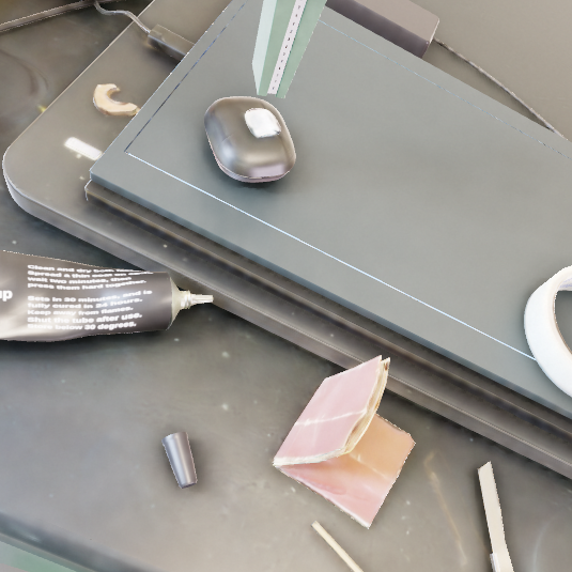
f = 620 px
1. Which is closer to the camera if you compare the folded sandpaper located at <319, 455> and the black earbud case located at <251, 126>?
the folded sandpaper
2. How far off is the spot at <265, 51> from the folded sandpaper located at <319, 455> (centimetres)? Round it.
about 20 centimetres
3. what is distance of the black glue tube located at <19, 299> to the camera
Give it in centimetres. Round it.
about 32 centimetres
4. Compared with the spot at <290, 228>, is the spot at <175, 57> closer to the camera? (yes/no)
no
